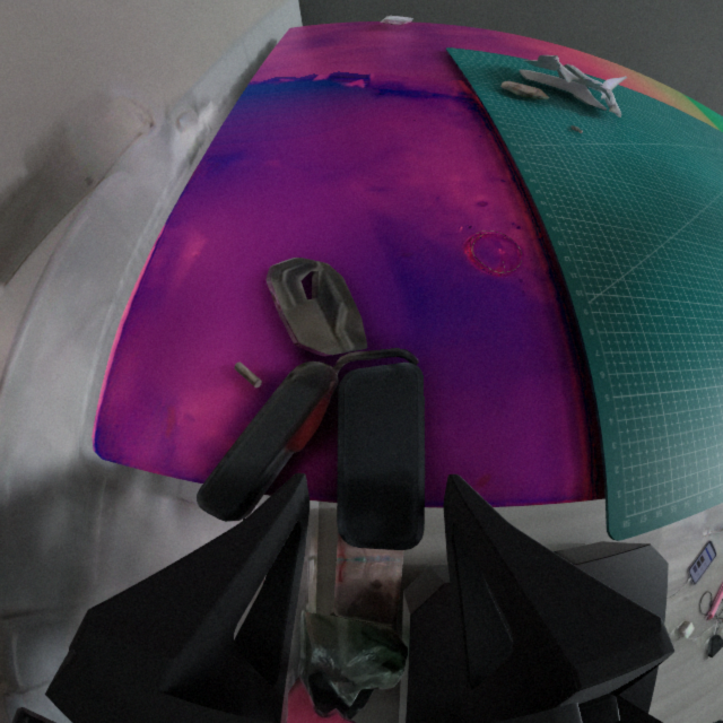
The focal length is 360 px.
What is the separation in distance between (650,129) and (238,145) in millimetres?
383

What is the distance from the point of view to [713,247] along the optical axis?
15.5 cm

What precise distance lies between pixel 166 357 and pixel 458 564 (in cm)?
14.5

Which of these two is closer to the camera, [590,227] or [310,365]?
[310,365]

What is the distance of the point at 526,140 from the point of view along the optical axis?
0.191m

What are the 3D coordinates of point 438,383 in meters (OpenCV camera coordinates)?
(0.030, 0.009, 0.137)

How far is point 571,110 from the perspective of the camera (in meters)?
0.217

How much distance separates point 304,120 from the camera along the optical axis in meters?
0.217

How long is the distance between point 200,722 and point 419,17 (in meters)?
0.917

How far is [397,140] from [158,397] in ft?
0.671

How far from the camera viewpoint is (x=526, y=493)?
12.0 cm

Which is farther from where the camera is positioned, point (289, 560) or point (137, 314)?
point (137, 314)

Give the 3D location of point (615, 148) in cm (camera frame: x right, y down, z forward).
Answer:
(20.1, -16.9, 19.6)

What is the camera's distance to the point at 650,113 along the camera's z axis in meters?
0.235

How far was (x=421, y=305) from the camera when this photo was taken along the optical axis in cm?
15.0

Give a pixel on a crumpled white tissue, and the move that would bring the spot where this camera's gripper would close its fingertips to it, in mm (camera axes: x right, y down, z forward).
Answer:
(580, 89), offset (200, -294, 114)

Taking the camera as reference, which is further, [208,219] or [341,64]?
[341,64]

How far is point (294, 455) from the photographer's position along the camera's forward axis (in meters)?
0.130
